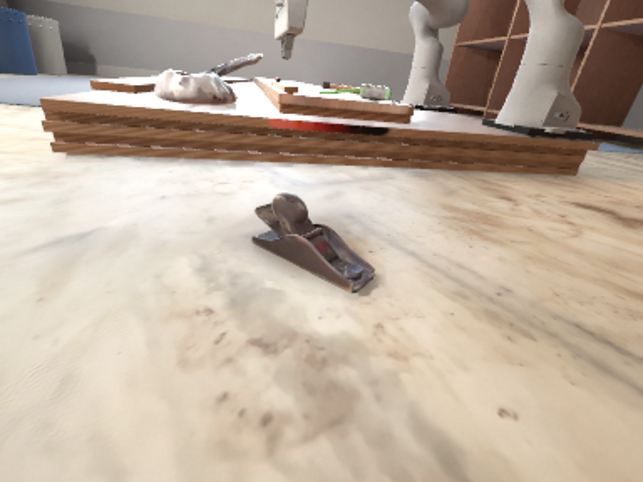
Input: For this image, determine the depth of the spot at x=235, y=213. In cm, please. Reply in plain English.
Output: From the viewpoint of this photo, the spot at x=235, y=213 is 40.6 cm away.
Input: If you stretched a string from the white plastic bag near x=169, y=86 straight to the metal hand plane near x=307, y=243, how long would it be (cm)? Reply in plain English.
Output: The direct distance between the white plastic bag near x=169, y=86 and the metal hand plane near x=307, y=243 works out to 51.8 cm.
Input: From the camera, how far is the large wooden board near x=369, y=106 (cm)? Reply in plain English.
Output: The estimated depth of the large wooden board near x=369, y=106 from the camera is 67.1 cm.
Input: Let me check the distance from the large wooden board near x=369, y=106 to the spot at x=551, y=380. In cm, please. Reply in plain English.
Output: The straight-line distance between the large wooden board near x=369, y=106 and the spot at x=551, y=380 is 60.8 cm.
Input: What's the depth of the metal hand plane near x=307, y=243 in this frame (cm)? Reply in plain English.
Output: The depth of the metal hand plane near x=307, y=243 is 28.3 cm.
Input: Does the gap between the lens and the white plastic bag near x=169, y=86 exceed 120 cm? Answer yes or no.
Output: no
